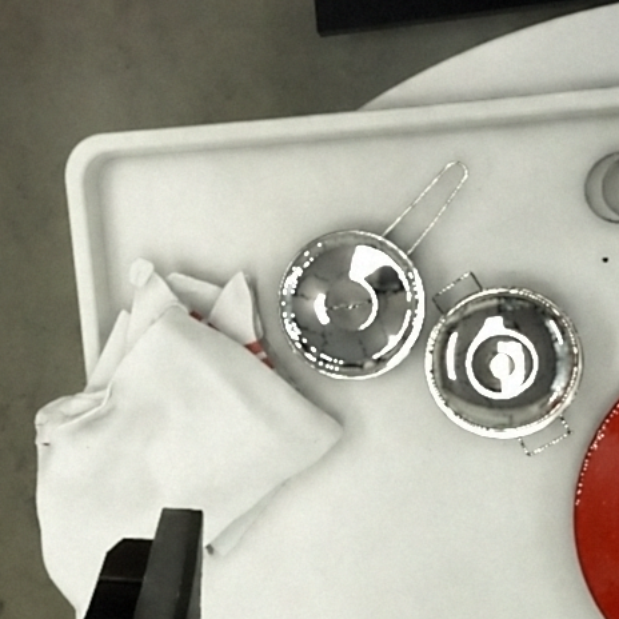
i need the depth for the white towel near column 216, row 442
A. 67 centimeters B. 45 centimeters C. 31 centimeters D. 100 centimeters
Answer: A.
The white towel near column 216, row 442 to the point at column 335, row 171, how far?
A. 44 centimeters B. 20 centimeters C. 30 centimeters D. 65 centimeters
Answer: B.
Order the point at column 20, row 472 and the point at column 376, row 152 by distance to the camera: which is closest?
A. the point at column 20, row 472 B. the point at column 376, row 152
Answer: B.
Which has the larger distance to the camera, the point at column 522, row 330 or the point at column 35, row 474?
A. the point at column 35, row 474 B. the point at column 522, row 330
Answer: A.
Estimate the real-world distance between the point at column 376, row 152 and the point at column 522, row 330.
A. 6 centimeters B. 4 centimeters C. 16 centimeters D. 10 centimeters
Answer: C.
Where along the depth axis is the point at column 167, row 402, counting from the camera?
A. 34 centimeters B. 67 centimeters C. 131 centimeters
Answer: B.
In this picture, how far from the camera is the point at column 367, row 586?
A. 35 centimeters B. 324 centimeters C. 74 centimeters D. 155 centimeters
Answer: C.
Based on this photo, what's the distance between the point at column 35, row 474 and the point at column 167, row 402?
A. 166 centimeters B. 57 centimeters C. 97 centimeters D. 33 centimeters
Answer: C.
